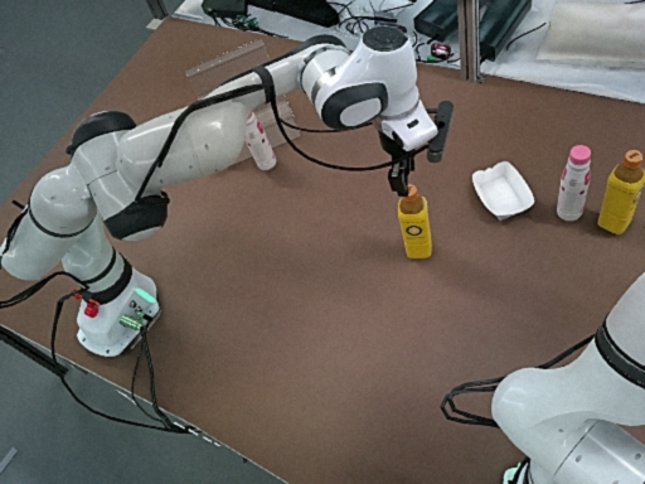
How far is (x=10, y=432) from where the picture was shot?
2.239 meters

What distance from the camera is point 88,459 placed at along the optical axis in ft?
6.931

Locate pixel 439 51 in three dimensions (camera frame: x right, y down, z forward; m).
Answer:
(0.339, -0.555, 1.759)

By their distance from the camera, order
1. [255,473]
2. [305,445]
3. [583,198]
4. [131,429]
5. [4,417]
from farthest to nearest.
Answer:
[4,417], [131,429], [255,473], [583,198], [305,445]

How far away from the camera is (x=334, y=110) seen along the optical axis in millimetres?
955

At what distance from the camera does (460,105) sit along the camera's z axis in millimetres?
1658

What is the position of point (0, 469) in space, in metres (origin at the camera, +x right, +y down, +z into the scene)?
(-1.148, 0.811, 2.158)

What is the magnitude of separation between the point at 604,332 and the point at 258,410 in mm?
801

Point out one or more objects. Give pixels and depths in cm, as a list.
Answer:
- white bottle (568, 204): 133.5 cm
- yellow bottle (408, 218): 128.5 cm
- cream cloth (601, 30): 167.3 cm

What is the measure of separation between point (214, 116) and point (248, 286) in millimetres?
642

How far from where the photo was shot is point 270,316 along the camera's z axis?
1.426 metres

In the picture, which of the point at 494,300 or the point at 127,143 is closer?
the point at 127,143

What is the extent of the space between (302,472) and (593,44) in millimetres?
1340

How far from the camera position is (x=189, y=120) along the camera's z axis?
911 mm

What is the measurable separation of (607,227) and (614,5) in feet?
2.526

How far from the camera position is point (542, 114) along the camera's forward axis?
157.8 cm

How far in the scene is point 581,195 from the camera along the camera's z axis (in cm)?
130.6

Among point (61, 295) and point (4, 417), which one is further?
point (4, 417)
